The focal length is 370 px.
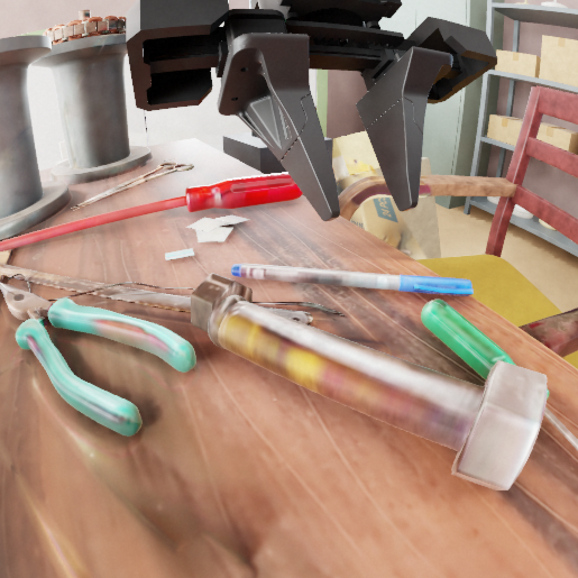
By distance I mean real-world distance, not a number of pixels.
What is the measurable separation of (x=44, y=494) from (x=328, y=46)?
0.221 metres

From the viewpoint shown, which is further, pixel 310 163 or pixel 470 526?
pixel 310 163

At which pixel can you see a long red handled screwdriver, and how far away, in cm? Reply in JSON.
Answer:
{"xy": [236, 195], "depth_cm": 29.1}

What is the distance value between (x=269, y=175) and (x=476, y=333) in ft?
0.713

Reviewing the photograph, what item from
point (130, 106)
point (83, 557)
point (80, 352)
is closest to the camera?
point (83, 557)

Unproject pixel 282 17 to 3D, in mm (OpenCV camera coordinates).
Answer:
(-3, -111, 123)

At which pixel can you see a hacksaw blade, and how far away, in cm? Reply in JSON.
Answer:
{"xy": [61, 283], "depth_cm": 20.3}

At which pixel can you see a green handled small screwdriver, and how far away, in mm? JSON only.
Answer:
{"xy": [450, 322], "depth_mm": 157}

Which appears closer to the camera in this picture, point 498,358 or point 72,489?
point 72,489

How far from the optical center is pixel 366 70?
17.5cm

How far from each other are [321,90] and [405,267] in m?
1.046

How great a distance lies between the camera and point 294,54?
12.1 cm

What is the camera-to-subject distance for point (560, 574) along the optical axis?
0.069 m

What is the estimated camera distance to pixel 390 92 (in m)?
0.155

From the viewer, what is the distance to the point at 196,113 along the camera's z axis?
35.69 inches

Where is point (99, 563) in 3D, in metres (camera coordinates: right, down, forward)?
(-0.057, 0.084, 0.080)

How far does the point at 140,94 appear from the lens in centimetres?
14.1

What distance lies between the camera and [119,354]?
0.159 meters

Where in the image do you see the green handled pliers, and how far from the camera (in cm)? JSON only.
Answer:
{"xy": [119, 331], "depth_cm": 15.6}

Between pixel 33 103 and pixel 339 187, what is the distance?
1.090 meters

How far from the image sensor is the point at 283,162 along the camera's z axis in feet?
0.517
